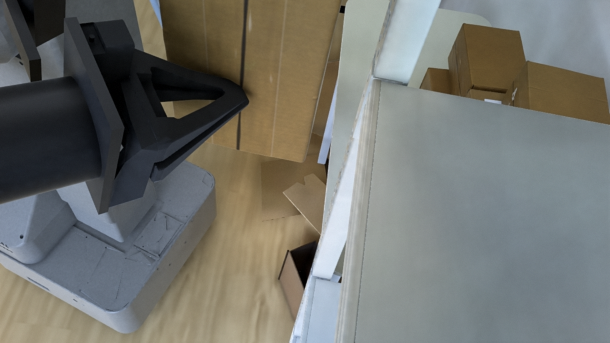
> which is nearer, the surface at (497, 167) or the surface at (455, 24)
surface at (497, 167)
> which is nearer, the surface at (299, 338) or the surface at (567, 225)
surface at (567, 225)
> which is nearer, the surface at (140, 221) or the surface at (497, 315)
surface at (497, 315)
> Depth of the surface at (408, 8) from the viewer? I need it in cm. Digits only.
40.0
